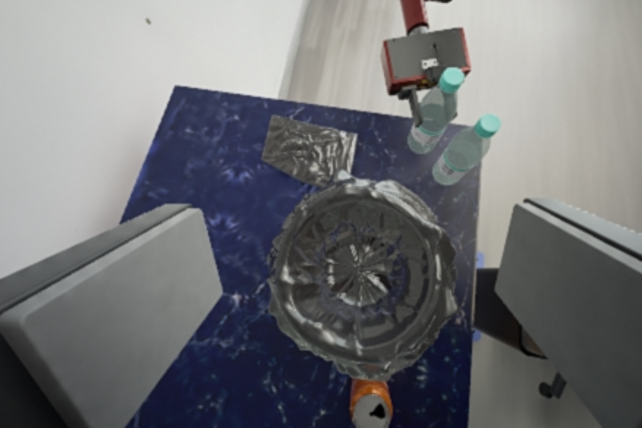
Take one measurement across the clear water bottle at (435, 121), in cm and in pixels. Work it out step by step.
True size ≈ 5.8 cm
Edges: (419, 113), (446, 127)
Apparent size = √((446 - 419)² + (127 - 113)²) = 30 px
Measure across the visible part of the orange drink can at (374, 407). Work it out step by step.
True size ≈ 6.2 cm
Edges: (350, 407), (390, 407)
Apparent size = 390 - 350 = 40 px
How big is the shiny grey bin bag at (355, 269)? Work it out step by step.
True size ≈ 22.3 cm
Edges: (288, 215), (438, 336)
Apparent size = √((438 - 288)² + (336 - 215)²) = 193 px
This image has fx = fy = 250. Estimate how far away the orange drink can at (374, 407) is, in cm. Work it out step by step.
Depth = focal length × true size / apparent size = 250 × 6.2 / 40 = 38.8 cm
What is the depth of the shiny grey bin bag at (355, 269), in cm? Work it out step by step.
Depth = focal length × true size / apparent size = 250 × 22.3 / 193 = 28.9 cm
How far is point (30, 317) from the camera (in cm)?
2.9
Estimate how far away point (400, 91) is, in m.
0.458
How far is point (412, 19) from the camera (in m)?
0.455
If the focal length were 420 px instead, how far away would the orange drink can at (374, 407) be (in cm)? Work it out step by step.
Depth = focal length × true size / apparent size = 420 × 6.2 / 40 = 65.1 cm
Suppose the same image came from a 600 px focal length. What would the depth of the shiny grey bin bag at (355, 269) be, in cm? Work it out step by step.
Depth = focal length × true size / apparent size = 600 × 22.3 / 193 = 69.3 cm
